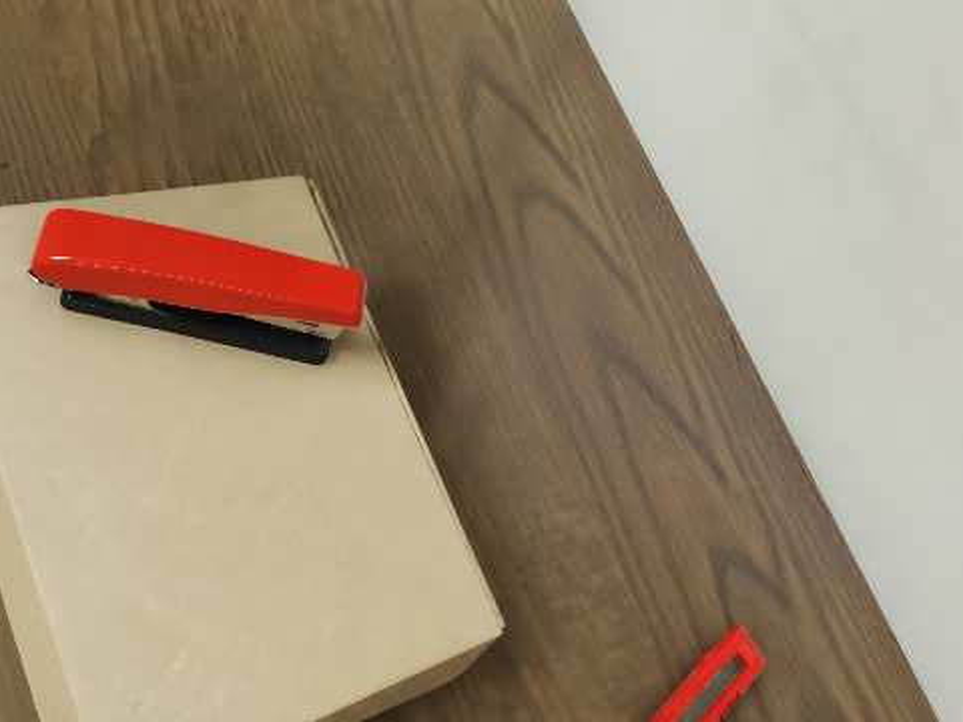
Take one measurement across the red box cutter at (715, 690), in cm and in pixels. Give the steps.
Real span ≈ 2.5 cm
Edge pixels: (693, 672), (732, 703)
Span in pixels = √((732 - 693)² + (703 - 672)²) = 50 px
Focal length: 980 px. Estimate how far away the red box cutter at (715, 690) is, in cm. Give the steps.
Depth = focal length · real span / span in pixels = 980 · 2.5 / 50 = 49.0 cm
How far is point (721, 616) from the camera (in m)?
0.52
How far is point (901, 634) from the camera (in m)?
0.57
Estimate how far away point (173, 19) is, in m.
0.53
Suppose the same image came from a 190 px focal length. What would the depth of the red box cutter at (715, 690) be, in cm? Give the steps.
Depth = focal length · real span / span in pixels = 190 · 2.5 / 50 = 9.5 cm
